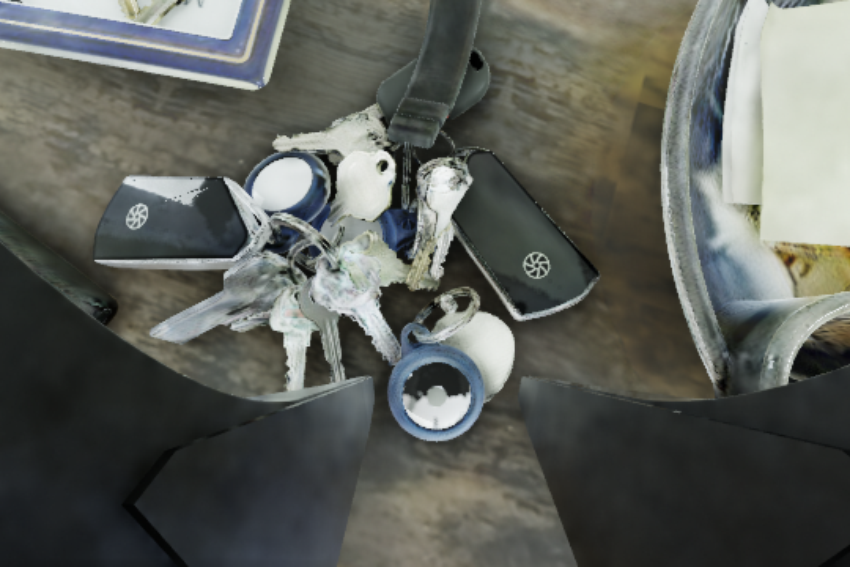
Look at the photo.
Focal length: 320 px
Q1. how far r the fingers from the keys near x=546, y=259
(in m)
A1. Roughly 0.062 meters.

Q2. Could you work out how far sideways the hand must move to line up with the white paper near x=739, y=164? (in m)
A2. Roughly 0.116 meters right for the white paper near x=739, y=164.

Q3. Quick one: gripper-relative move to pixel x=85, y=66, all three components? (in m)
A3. To get to pixel x=85, y=66: 0.166 meters left, 0.104 meters up and 0.096 meters forward.

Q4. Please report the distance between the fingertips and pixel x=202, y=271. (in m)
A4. Around 0.114 meters to pixel x=202, y=271.

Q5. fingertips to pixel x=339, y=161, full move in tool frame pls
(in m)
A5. Pixel x=339, y=161 is 0.044 meters left, 0.069 meters up and 0.059 meters forward.

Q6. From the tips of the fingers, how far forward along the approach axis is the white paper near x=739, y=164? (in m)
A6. 0.050 meters ahead.

